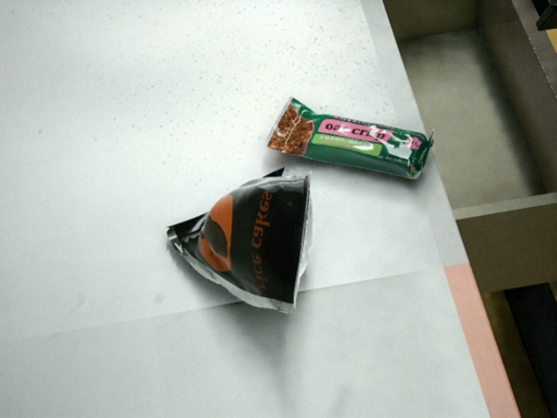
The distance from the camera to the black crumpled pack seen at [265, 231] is 89 cm.
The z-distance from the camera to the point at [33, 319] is 94 cm.
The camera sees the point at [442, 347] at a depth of 88 cm.
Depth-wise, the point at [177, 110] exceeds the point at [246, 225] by 18 cm.
